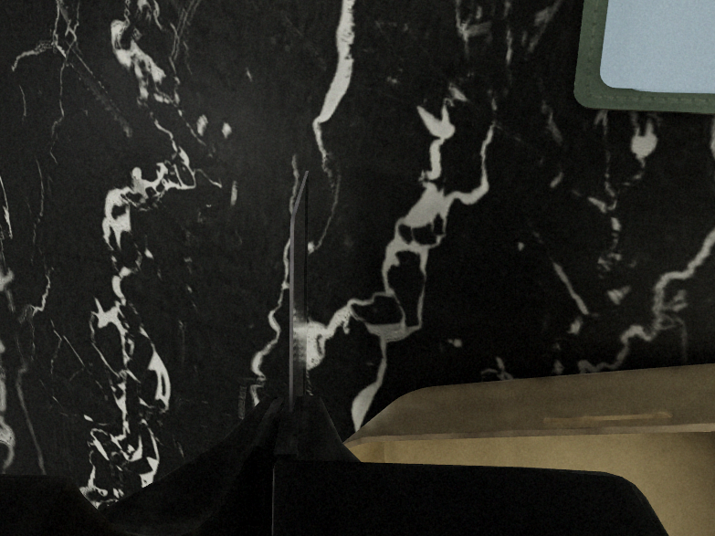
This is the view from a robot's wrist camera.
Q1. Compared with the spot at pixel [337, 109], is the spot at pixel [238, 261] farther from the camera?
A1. yes

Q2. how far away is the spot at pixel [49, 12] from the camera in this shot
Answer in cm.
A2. 25.9

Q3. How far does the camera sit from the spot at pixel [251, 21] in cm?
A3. 21.3

